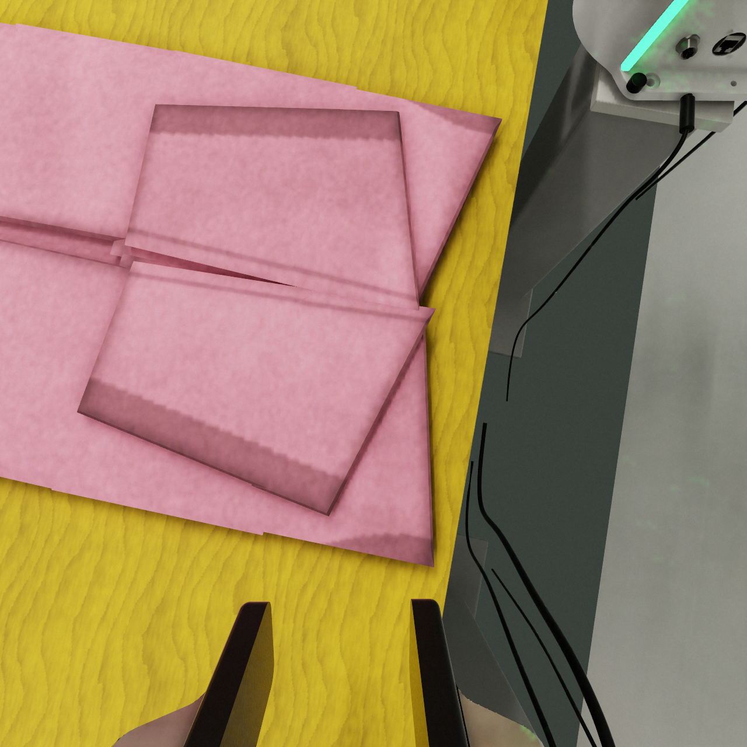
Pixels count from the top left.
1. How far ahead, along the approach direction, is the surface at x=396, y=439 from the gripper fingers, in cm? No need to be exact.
Counting only the direction the gripper points, the surface at x=396, y=439 is ahead of the jaw tips by 6 cm.
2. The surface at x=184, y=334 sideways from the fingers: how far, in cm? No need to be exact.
To line the gripper up with the surface at x=184, y=334, it needs to move 6 cm to the left.
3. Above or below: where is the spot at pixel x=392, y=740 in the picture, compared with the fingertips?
The spot at pixel x=392, y=740 appears below the fingertips in the picture.
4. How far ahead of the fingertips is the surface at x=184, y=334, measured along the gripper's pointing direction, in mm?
The surface at x=184, y=334 lies ahead of the gripper tips, along the gripper axis, by 71 mm.
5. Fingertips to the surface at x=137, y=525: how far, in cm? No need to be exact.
The Euclidean distance from the gripper fingertips to the surface at x=137, y=525 is 10 cm.
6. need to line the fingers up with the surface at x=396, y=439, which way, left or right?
The surface at x=396, y=439 lies to the gripper's right.
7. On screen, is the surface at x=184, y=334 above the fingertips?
Yes.
